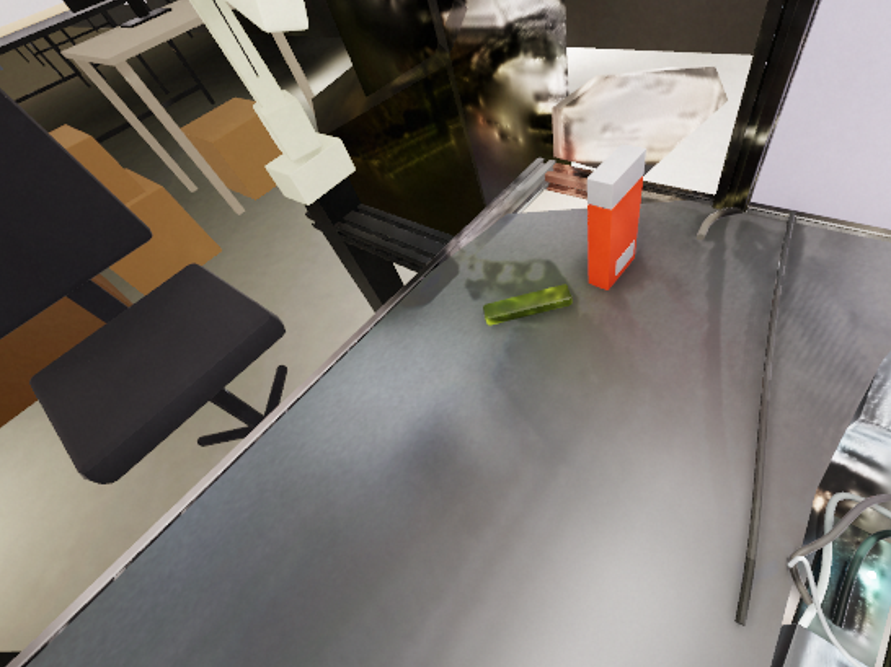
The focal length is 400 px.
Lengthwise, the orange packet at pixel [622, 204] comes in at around 4.6 in.
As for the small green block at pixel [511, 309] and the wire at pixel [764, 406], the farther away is the small green block.
